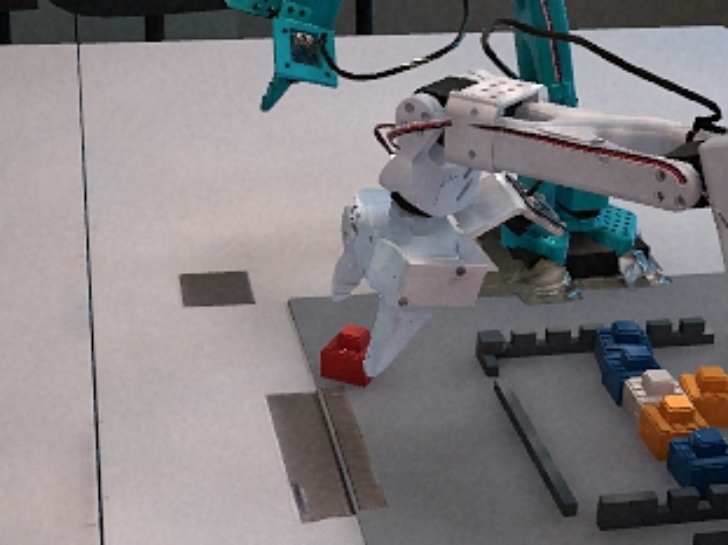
What distance is there between the surface at (x=703, y=239) and the orange toy brick seen at (x=661, y=419)? around 0.348 metres
What's the straight distance from the surface at (x=239, y=532) over to the surface at (x=389, y=244)? around 0.181 metres
Pick the farther one: the surface at (x=195, y=440) or the surface at (x=169, y=87). the surface at (x=169, y=87)
Is the orange toy brick seen at (x=661, y=419) set back farther from the camera than the surface at (x=232, y=309)? Return a boolean. false
The surface at (x=169, y=87) from the surface at (x=195, y=440), distance? around 0.706 metres
the surface at (x=389, y=244) further than 0.6 metres from cam
Return a boolean. true
What's the range from the camera to the surface at (x=101, y=323)? around 0.990 metres
